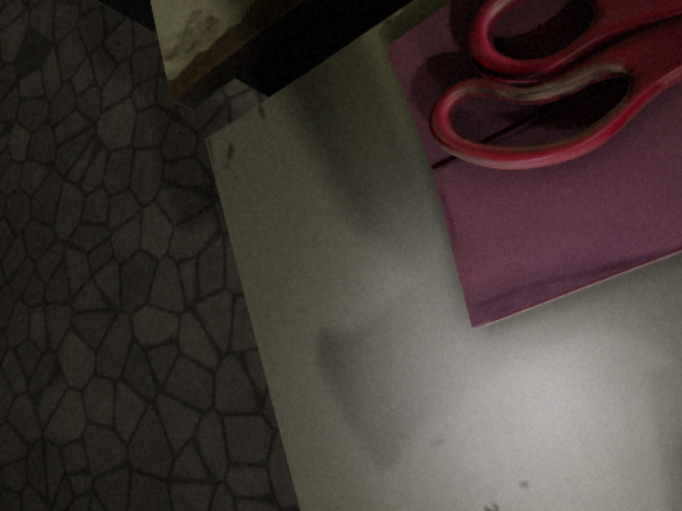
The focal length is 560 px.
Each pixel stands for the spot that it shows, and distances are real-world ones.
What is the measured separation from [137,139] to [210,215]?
0.425 m

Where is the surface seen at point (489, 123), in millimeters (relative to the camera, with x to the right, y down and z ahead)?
(68, -60, 255)

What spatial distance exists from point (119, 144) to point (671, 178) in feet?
6.195

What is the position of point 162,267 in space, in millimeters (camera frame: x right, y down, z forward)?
(-520, 36, 1697)

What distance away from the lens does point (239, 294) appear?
1.528 m

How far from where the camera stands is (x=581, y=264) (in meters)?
0.224

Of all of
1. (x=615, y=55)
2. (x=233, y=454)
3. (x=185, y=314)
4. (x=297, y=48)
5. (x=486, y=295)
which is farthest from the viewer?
(x=185, y=314)

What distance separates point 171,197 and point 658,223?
1.634 meters

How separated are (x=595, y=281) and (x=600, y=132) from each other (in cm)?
6.0

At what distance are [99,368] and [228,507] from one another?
2.087 ft

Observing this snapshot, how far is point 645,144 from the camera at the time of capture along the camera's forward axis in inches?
8.48

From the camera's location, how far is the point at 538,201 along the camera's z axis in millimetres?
237

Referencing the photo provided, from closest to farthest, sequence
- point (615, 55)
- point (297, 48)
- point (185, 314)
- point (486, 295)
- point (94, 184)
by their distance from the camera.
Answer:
point (615, 55) < point (486, 295) < point (297, 48) < point (185, 314) < point (94, 184)

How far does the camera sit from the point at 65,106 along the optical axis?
205.7cm

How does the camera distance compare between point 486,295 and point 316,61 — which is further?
point 316,61

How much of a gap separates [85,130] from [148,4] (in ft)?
4.601

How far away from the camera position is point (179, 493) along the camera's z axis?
1556mm

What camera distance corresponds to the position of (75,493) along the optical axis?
1.781 meters

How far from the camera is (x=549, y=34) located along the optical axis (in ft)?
0.793

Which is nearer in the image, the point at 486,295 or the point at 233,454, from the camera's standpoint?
the point at 486,295

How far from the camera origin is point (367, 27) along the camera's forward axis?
141.2cm

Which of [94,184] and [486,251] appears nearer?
[486,251]

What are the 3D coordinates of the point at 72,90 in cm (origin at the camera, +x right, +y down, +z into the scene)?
(-92.9, -57.4, 204.5)
